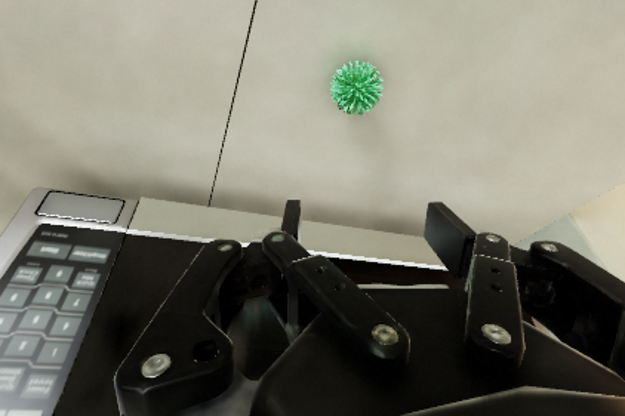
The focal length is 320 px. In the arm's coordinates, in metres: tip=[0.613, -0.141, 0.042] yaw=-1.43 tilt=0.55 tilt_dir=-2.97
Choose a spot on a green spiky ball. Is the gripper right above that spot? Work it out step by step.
Green spiky ball: at (360, 91)
Where the gripper would land: (345, 101)
Gap right in the picture ≈ 0.009 m
Gap up in the picture ≈ 0.012 m
Picture right, in the arm's axes = (cos(yaw), sin(yaw)) = (cos(-1.43), sin(-1.43)) = (0.140, -0.990)
Picture up, in the arm's axes = (-sin(yaw), cos(yaw)) = (0.990, 0.140)
Move = gap right × picture right + gap up × picture up = 0.009 × (0.140, -0.990) + 0.012 × (0.990, 0.140) = (0.013, -0.007) m
Goal = tip + move = (0.613, -0.141) + (0.013, -0.007) = (0.626, -0.148) m
Length of the move = √(0.013² + (-0.007)²) = 0.015 m
Lined up (within 0.02 m)? 0.015 < 0.02, so yes
